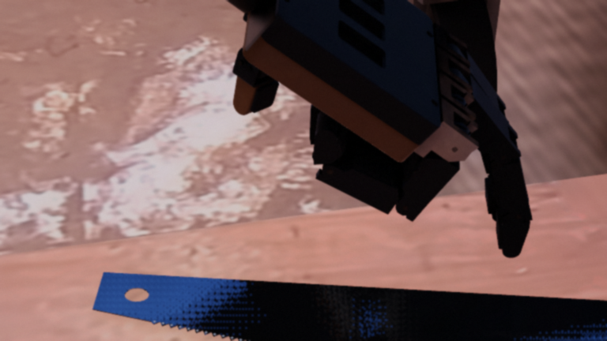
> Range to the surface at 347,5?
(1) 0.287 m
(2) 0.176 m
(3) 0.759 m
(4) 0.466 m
3
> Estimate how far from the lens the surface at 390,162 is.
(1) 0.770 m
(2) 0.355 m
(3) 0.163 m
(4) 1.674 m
1
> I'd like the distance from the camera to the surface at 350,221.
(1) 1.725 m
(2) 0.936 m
2
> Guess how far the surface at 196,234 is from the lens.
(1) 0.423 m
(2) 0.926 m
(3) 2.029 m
2
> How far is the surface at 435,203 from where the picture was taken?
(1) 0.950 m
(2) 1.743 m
1
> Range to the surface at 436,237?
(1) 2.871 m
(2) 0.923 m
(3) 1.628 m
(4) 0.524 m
2
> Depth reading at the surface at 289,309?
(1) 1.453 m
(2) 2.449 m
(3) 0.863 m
3
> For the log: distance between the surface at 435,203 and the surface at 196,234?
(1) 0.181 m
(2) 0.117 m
1
